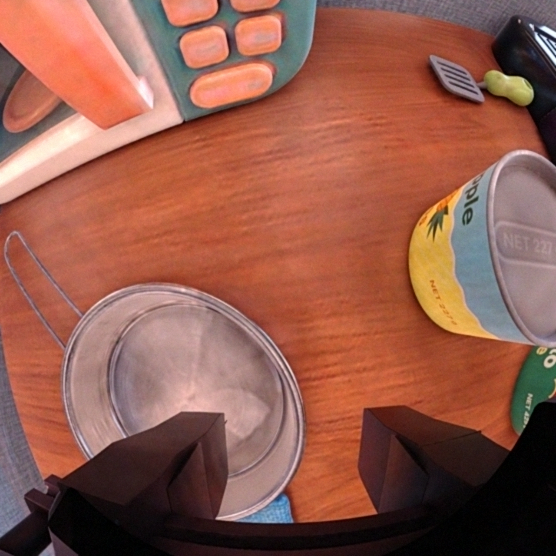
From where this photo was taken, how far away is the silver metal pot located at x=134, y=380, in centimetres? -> That's 10.9 centimetres.
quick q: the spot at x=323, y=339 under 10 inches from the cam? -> Yes
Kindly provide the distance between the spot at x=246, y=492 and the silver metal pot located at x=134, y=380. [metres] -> About 0.070 metres apart.
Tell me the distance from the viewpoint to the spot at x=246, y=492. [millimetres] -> 87 millimetres from the camera.
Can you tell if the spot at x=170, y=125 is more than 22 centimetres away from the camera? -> No
